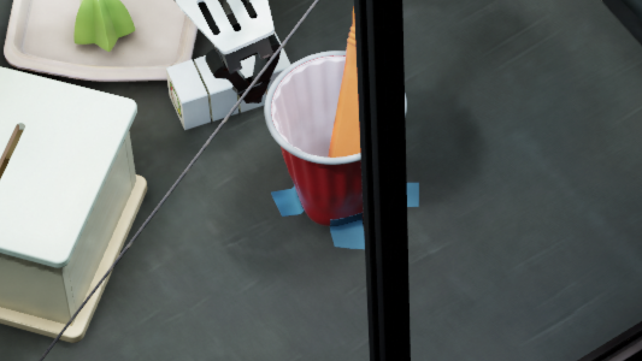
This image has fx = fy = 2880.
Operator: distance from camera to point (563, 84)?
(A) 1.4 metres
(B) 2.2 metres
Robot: B
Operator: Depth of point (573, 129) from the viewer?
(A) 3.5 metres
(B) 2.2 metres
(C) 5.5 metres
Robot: B
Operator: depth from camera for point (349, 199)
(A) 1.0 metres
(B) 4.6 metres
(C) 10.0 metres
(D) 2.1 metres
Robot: D
